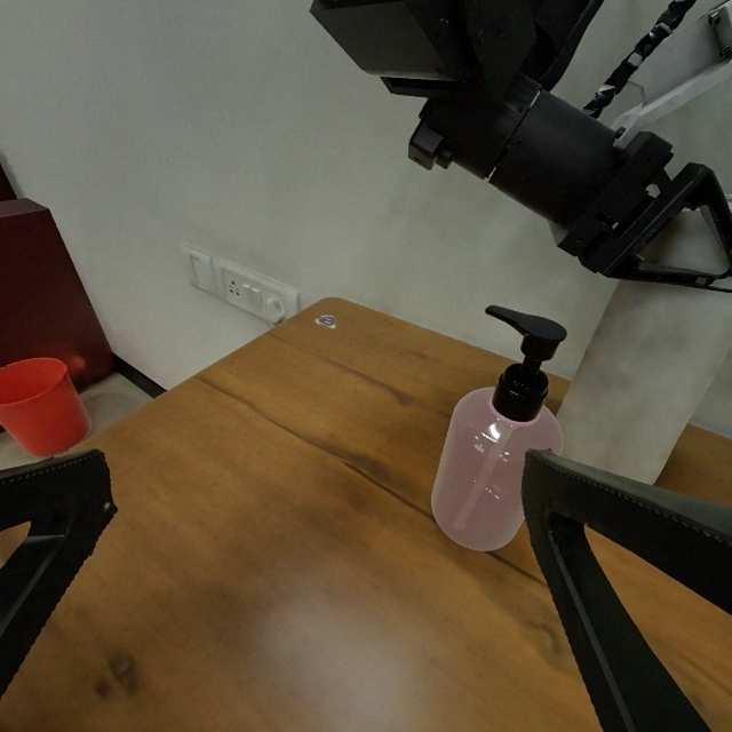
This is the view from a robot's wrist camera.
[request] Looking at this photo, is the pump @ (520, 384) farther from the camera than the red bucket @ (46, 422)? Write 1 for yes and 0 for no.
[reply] 0
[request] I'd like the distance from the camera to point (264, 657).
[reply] About 21.1 centimeters.
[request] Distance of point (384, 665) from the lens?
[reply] Estimated at 21.0 centimeters.
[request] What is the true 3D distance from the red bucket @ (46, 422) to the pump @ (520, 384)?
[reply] It comes to 130.1 centimeters.
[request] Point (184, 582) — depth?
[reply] The camera is 23.9 centimeters from point (184, 582).
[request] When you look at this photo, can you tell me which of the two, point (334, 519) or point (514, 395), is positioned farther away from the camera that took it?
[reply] Point (334, 519) is further.
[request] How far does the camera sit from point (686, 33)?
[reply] I'd say 19.0 centimeters.
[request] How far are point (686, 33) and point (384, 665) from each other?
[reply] Estimated: 37.1 centimeters.
